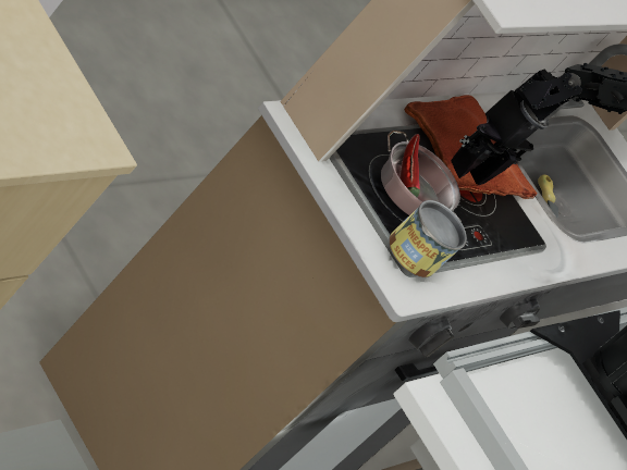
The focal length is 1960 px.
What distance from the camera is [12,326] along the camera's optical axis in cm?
246.2

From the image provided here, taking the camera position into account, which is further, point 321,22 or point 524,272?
point 321,22

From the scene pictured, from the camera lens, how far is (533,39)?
2403mm

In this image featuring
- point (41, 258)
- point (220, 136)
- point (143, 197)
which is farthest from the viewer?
point (220, 136)

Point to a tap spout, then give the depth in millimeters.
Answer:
[602,59], 2499 millimeters

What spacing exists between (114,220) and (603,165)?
67.5 centimetres

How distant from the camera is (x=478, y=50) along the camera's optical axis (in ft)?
7.660

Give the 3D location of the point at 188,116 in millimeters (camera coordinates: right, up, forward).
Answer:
(-189, 179, 2968)

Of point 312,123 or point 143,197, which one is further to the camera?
point 143,197

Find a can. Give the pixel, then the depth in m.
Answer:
[403, 245], 2.091 m

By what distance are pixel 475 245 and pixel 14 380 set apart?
0.606m

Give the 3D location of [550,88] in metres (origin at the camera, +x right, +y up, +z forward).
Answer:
(0.257, 0.159, 2.125)

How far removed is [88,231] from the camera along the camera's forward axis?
2.664 metres

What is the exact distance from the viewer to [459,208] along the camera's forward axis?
224.1 centimetres

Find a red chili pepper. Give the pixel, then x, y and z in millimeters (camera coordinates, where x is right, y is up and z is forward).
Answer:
[410,168], at (108, 74, 2173)

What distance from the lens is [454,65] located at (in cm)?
233.3

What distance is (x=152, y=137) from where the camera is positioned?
2881mm

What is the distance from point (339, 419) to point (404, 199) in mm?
299

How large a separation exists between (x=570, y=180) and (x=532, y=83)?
439mm

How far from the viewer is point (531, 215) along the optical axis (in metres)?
2.344
